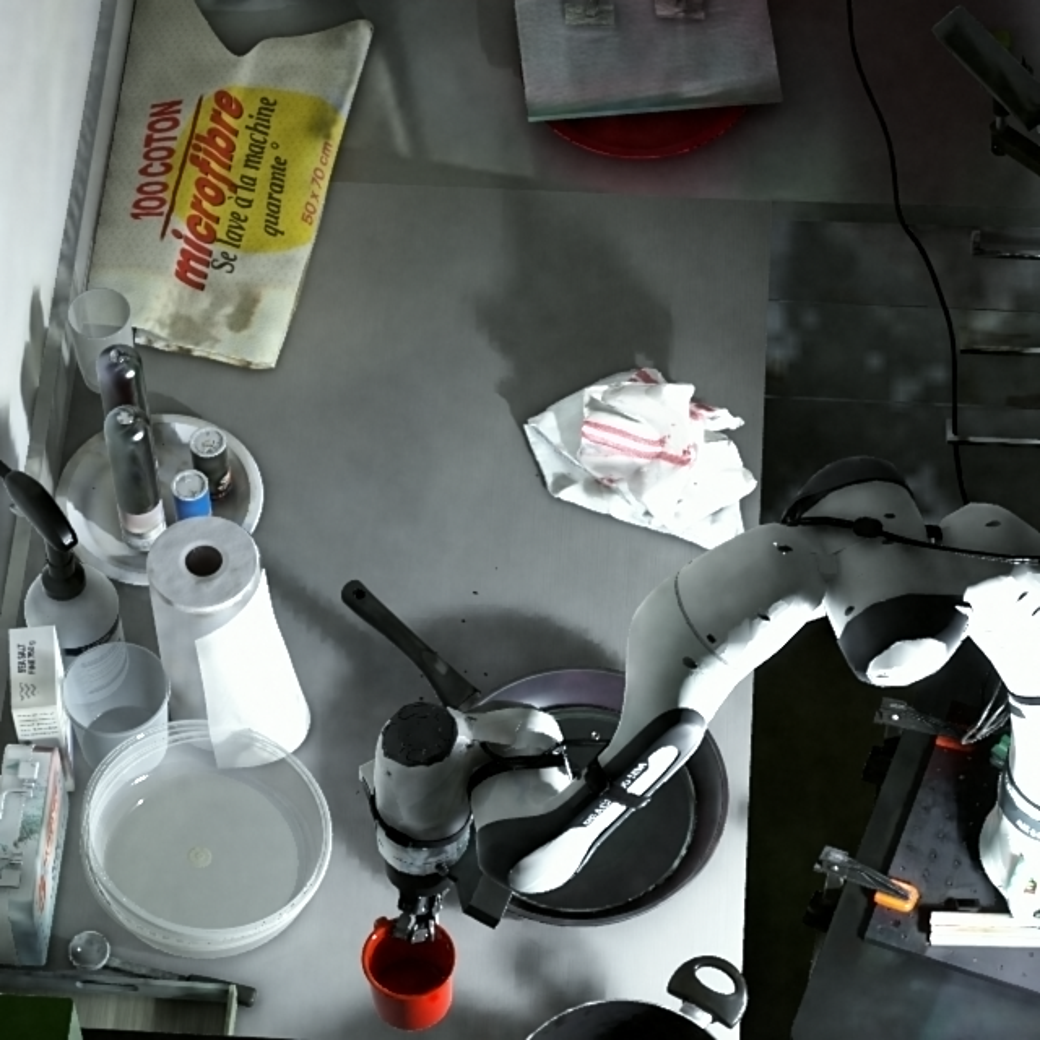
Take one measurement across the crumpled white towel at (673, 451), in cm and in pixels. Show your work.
Physical size ≈ 21.6 cm
Opposite edges: (583, 388), (739, 497)
Size in the image = √((739 - 583)² + (497 - 388)²) = 190 px
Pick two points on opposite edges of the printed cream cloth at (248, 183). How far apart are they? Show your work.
Physical size ≈ 26.0 cm
Opposite edges: (109, 160), (324, 197)
Size in the image = √((324 - 109)² + (197 - 160)²) = 218 px
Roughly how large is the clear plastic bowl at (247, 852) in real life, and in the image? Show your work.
Physical size ≈ 25.5 cm
Opposite edges: (80, 830), (321, 830)
Size in the image = 321 - 80 = 241 px
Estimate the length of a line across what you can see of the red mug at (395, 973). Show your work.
Physical size ≈ 8.7 cm
Opposite edges: (362, 969), (451, 980)
Size in the image = √((451 - 362)² + (980 - 969)²) = 90 px
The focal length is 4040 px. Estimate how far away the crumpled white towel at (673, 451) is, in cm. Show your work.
Depth = focal length × physical size / size in the image = 4040 × 21.6 / 190 = 459.3 cm
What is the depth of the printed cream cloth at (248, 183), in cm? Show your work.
Depth = focal length × physical size / size in the image = 4040 × 26.0 / 218 = 481.8 cm
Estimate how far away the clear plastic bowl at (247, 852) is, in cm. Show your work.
Depth = focal length × physical size / size in the image = 4040 × 25.5 / 241 = 427.5 cm
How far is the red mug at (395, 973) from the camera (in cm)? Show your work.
Depth = focal length × physical size / size in the image = 4040 × 8.7 / 90 = 390.5 cm
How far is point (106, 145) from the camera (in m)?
4.756
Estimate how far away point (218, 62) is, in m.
4.834
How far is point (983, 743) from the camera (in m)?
4.250
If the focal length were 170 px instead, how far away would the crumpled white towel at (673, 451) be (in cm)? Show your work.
Depth = focal length × physical size / size in the image = 170 × 21.6 / 190 = 19.3 cm
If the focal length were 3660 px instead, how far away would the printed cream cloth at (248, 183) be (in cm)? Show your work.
Depth = focal length × physical size / size in the image = 3660 × 26.0 / 218 = 436.5 cm
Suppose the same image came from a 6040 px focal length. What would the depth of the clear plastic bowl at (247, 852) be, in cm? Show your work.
Depth = focal length × physical size / size in the image = 6040 × 25.5 / 241 = 639.1 cm
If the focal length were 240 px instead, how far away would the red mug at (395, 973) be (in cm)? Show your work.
Depth = focal length × physical size / size in the image = 240 × 8.7 / 90 = 23.2 cm
